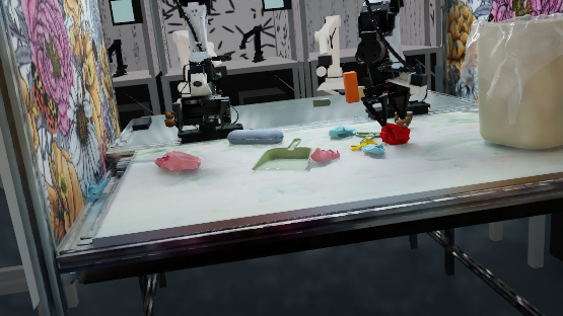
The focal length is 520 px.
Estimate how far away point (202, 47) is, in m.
1.408
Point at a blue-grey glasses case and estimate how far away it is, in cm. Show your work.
Position in the image: (265, 137)
Edges: (227, 137), (284, 137)
Size in the image = 284 − 227 = 57 px
Actual size ≈ 16.5 cm
Depth = focal length × actual size ÷ size in the image = 520 × 16.5 ÷ 57 = 150.5 cm
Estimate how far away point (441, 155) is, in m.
1.168
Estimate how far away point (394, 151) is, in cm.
124.5
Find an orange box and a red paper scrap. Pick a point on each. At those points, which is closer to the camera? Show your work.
Orange box: pixel (354, 96), depth ≈ 200.2 cm
Red paper scrap: pixel (400, 137), depth ≈ 128.2 cm
Compare the depths: 128.2 < 200.2
Answer: red paper scrap
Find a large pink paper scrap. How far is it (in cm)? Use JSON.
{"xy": [168, 160], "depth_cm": 124.9}
